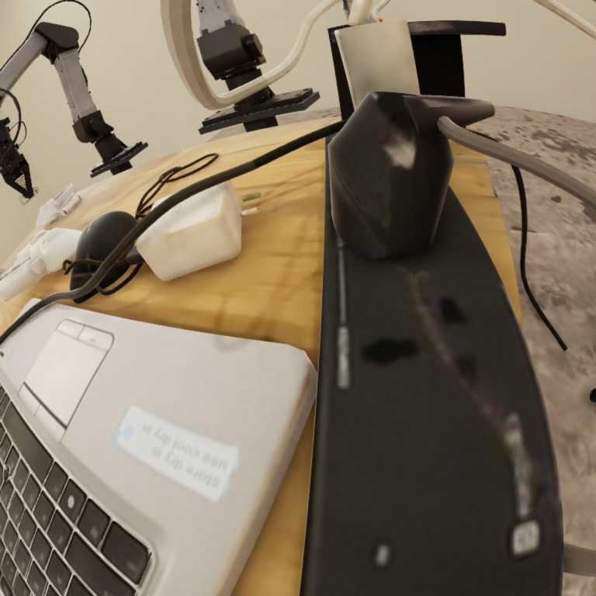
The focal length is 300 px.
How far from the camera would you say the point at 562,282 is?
0.301 meters

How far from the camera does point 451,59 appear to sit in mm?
153

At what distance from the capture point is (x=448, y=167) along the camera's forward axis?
0.078 m

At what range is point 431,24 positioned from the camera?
0.129 meters

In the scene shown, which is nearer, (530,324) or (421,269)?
(421,269)

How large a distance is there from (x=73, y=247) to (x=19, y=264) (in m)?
0.087

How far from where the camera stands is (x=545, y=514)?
3.4cm

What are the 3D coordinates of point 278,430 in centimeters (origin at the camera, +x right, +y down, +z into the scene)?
(-0.6, 4.1, 8.5)

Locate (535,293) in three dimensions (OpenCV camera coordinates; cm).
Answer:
(31.2, -0.6, 30.6)

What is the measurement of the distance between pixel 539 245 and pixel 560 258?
4.1 cm

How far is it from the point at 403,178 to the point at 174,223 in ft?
0.417

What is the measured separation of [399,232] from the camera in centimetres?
8.7

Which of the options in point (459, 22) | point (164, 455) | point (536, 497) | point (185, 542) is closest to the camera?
point (536, 497)

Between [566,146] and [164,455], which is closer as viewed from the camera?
[164,455]

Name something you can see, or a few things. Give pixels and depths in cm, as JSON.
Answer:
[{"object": "black laptop power cord", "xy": [168, 202], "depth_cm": 14.9}, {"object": "white cables", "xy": [184, 63], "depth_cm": 4.1}, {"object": "thin cord", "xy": [490, 147], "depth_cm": 5.7}, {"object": "black mouse cord", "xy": [140, 213], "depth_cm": 26.8}, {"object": "black plug", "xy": [369, 160], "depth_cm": 7.7}]

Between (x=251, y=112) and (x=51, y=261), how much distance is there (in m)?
0.366

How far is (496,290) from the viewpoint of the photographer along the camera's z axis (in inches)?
2.92

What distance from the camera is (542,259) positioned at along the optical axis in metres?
0.336
